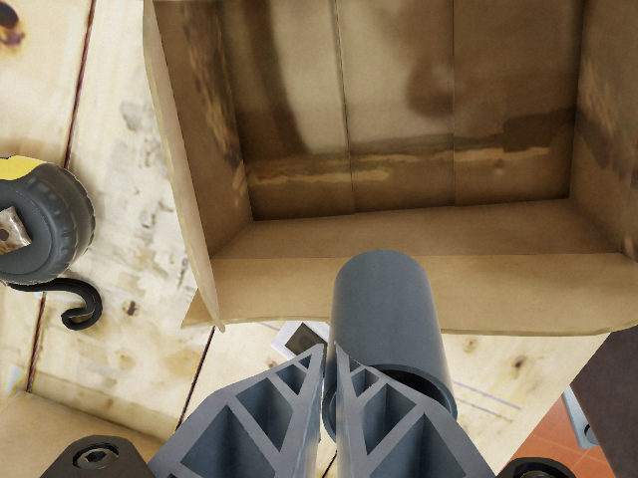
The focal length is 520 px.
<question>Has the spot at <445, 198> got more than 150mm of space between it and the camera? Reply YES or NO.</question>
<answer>YES</answer>
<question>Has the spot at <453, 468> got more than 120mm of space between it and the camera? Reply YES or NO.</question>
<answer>NO</answer>
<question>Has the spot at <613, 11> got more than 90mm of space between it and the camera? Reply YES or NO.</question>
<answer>YES</answer>
